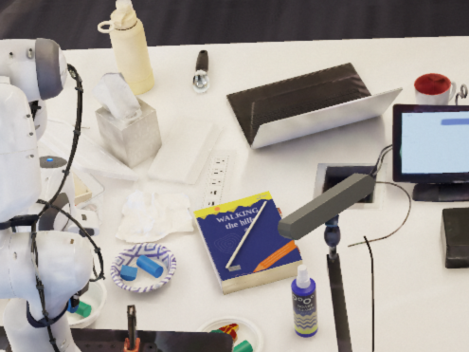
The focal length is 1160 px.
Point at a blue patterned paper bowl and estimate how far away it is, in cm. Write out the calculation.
Position in the image: (152, 284)
Edges: (110, 267), (176, 267)
Size in pixels = 176 − 110 = 66 px
Actual size ≈ 14.9 cm
Depth = focal length × actual size ÷ size in pixels = 1160 × 14.9 ÷ 66 = 261.9 cm
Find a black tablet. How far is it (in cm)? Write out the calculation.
Position in the image: (435, 153)
Edges: (452, 105), (452, 201)
Size in pixels = 201 − 105 = 96 px
Actual size ≈ 21.9 cm
Depth = focal length × actual size ÷ size in pixels = 1160 × 21.9 ÷ 96 = 264.6 cm
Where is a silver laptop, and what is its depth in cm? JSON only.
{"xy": [335, 102], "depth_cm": 294.3}
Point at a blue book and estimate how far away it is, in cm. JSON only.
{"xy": [263, 246], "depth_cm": 258.0}
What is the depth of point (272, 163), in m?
2.836
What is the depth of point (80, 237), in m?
1.914
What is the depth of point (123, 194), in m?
2.838
